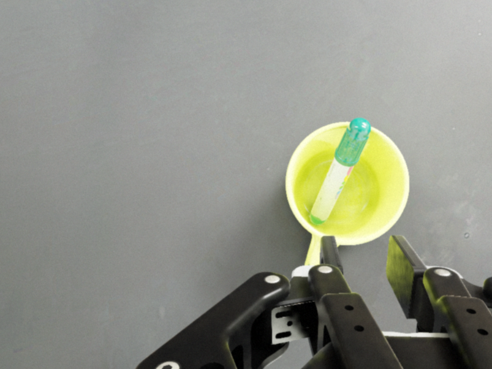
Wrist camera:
The along-axis distance from the fingertips to the surface at (55, 105) works out to 20.6 centimetres.
Taken left-right from the claw, the green marker near (320, 213) is located 1.1 centimetres left.
Right now, the surface at (244, 132) is 21.6 centimetres from the gripper tips.
Along the gripper's pointing direction, the green marker near (320, 213) lies ahead of the fingertips by 13.5 centimetres.
Viewed through the wrist-mounted camera, the surface at (491, 64) is displaced vertically from the gripper's boresight by 10.1 centimetres up.
